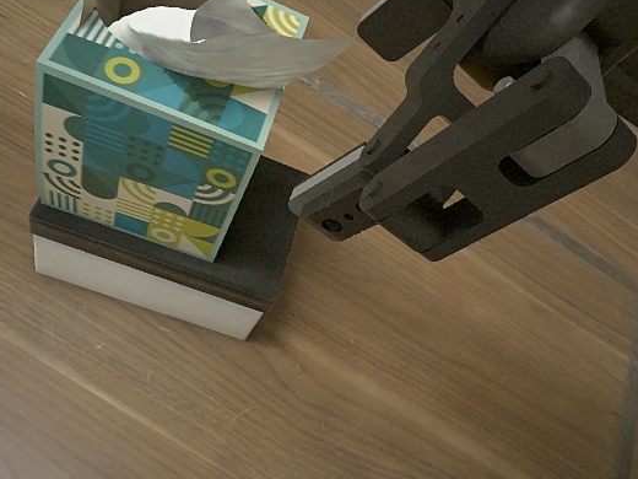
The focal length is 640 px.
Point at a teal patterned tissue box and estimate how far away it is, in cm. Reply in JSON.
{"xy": [196, 139], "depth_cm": 32.0}
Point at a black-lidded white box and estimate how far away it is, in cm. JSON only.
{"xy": [98, 276], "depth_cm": 44.4}
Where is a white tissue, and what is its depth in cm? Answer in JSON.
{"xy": [249, 59], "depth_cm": 31.6}
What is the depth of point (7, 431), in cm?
40.1
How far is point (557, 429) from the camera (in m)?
0.559
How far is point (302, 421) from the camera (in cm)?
47.6
